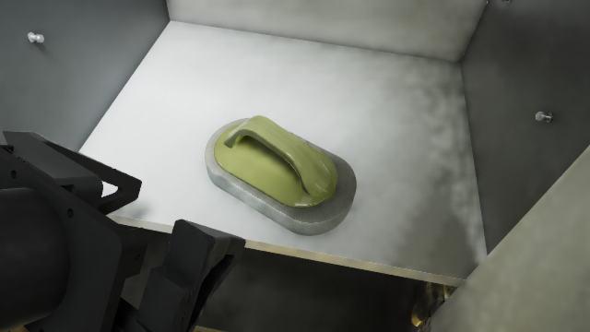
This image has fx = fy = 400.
The actual length of the green scrubber is close to 13.9 centimetres.
The green scrubber has a width of 7.2 centimetres.
